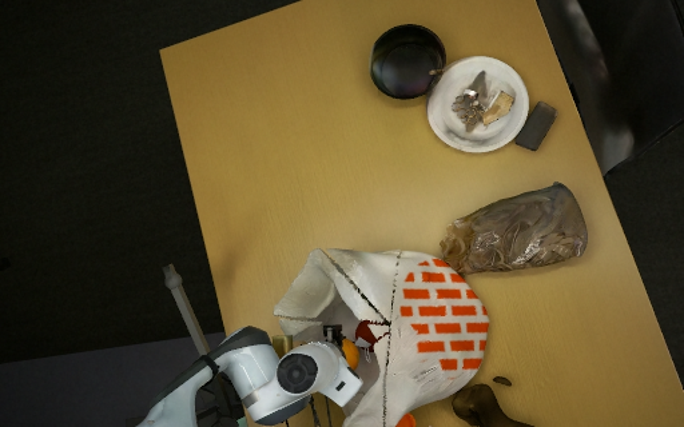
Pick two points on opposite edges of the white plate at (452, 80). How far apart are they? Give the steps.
Physical size ~ 23.1 cm
Edges: (450, 146), (506, 64)
Size in the image = sqrt((506 - 450)**2 + (146 - 64)**2) = 99 px
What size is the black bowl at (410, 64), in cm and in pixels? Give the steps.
Physical size ~ 17.8 cm
Edges: (368, 62), (445, 62)
Size in the image = 445 - 368 = 77 px
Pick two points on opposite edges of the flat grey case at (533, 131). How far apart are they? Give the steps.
Physical size ~ 11.3 cm
Edges: (524, 147), (549, 105)
Size in the image = sqrt((549 - 524)**2 + (147 - 105)**2) = 49 px
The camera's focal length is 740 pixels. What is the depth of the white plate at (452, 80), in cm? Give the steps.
Distance = focal length * physical size / size in the image = 740 * 23.1 / 99 = 172.7 cm
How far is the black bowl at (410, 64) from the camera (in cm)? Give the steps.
Distance = focal length * physical size / size in the image = 740 * 17.8 / 77 = 171.1 cm
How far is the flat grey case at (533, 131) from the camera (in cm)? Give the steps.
Distance = focal length * physical size / size in the image = 740 * 11.3 / 49 = 170.7 cm
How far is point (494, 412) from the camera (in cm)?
151.8
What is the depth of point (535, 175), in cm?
165.3
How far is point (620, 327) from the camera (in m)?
1.558
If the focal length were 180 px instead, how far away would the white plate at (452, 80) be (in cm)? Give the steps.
Distance = focal length * physical size / size in the image = 180 * 23.1 / 99 = 42.0 cm
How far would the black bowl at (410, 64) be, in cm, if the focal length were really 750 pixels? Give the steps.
Distance = focal length * physical size / size in the image = 750 * 17.8 / 77 = 173.4 cm
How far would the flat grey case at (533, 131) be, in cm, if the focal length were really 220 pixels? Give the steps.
Distance = focal length * physical size / size in the image = 220 * 11.3 / 49 = 50.7 cm
